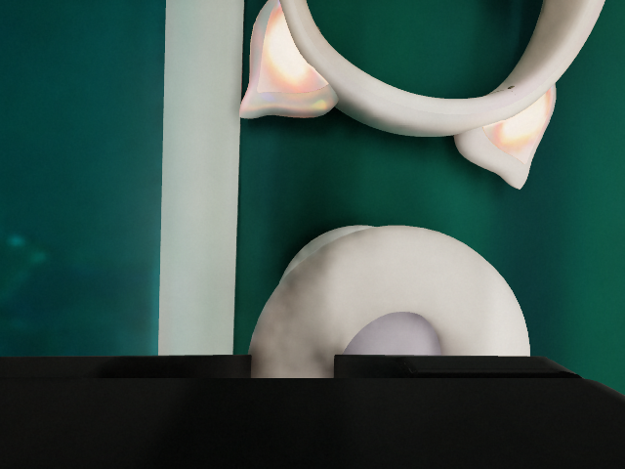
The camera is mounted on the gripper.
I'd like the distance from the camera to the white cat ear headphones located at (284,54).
14.8 cm
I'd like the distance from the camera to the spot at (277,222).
17.9 cm
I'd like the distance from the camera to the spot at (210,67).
16.5 cm
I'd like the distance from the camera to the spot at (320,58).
14.5 cm
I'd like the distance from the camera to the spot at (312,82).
14.9 cm
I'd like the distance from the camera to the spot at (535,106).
16.1 cm
